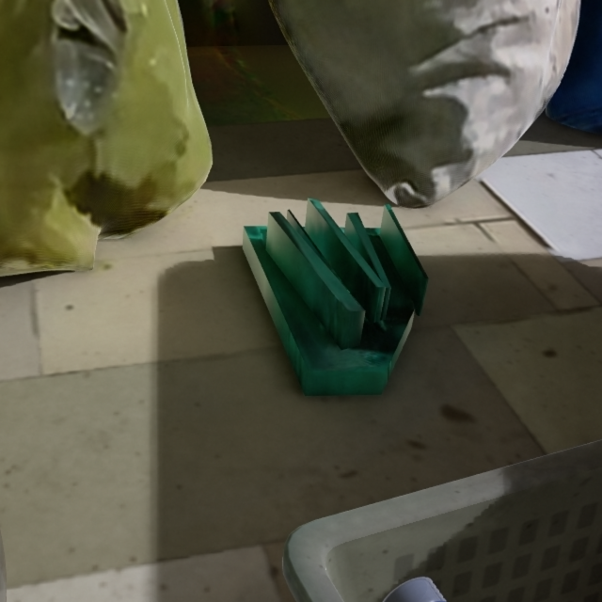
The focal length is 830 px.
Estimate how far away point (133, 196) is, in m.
0.828
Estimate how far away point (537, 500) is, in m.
0.435
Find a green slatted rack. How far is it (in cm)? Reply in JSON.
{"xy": [320, 312], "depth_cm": 72.5}
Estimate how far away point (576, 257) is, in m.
0.879
